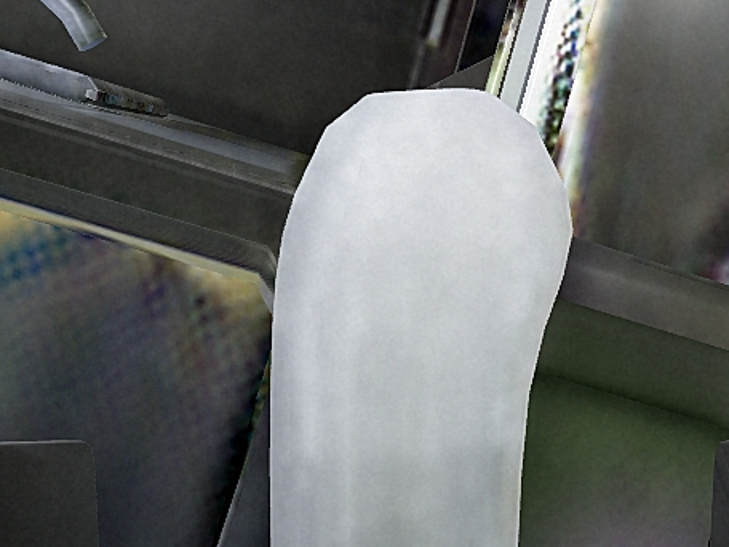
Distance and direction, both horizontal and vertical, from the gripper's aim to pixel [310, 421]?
Left: 0.8 centimeters / up: 0.3 centimeters.
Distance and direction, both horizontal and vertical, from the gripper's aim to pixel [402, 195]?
Left: 0.0 centimeters / up: 2.3 centimeters.
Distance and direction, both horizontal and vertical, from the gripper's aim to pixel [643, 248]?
Right: 3.7 centimeters / up: 0.4 centimeters.
